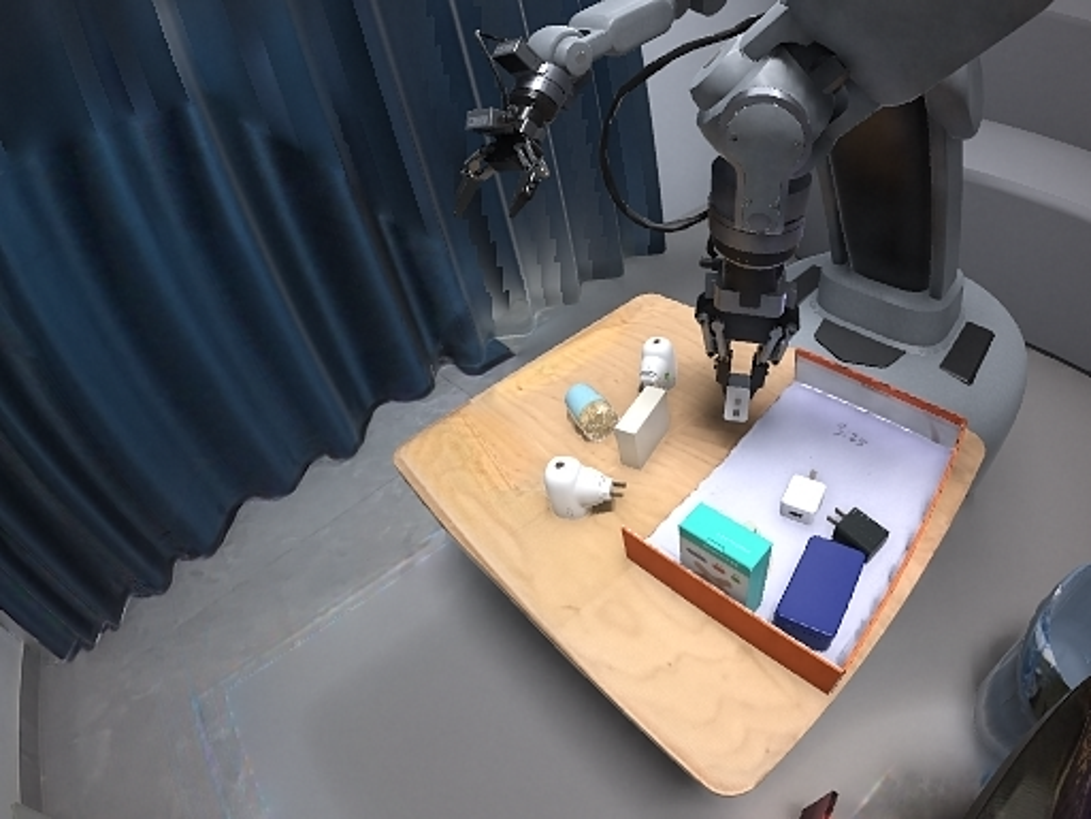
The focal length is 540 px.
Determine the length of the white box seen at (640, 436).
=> 8.4 cm.
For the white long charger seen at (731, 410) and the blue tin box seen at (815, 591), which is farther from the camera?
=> The white long charger.
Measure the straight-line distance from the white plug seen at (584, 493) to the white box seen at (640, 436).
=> 8.3 cm.
